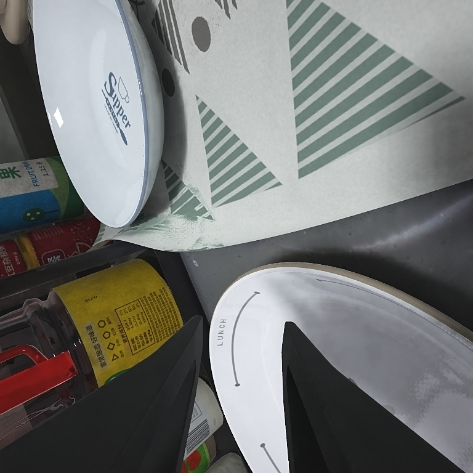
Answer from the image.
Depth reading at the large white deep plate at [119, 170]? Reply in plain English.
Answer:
The camera is 30.0 cm from the large white deep plate at [119, 170].
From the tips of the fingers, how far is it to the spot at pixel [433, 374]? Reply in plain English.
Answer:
8.4 cm, roughly.
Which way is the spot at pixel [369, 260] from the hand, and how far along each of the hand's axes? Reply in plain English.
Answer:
I'd say 5.7 cm right, 0.8 cm up and 4.2 cm forward.
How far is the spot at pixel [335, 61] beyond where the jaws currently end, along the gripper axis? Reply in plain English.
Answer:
Roughly 6.0 cm ahead of the tips.
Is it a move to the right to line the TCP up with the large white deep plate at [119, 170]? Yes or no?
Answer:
No.
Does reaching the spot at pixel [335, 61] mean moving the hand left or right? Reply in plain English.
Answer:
My answer: right.
